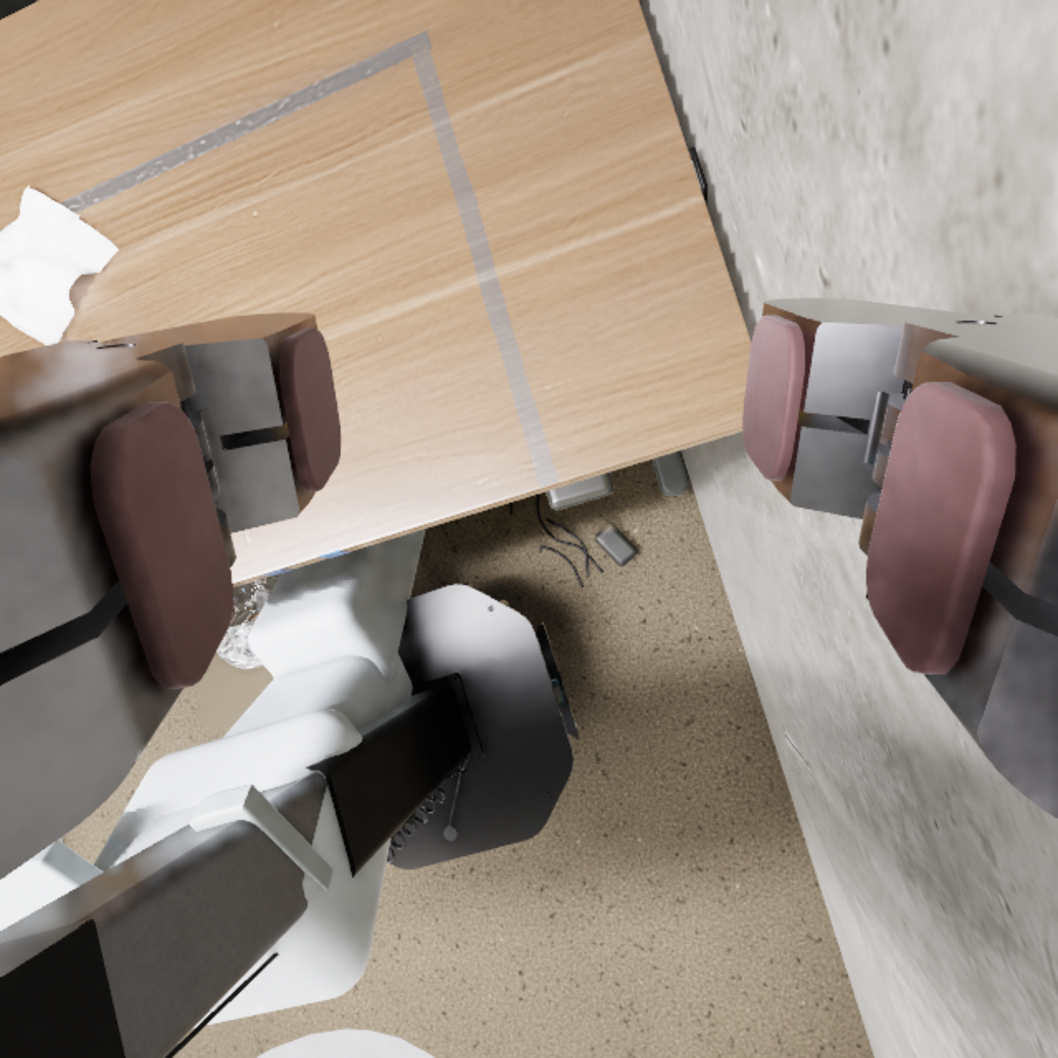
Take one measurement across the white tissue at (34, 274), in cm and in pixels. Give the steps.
Actual size: about 14.4 cm
Edges: (6, 319), (75, 213)
Apparent size = sqrt((75 - 6)^2 + (319 - 213)^2) = 126 px
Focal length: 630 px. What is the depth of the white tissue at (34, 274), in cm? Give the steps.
Distance from the camera = focal length * actual size / apparent size = 630 * 14.4 / 126 = 72.0 cm
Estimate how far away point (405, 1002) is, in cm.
152.6
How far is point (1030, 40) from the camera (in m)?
0.20
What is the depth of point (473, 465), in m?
0.61
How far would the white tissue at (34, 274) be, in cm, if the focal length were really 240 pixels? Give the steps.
Distance from the camera = focal length * actual size / apparent size = 240 * 14.4 / 126 = 27.4 cm
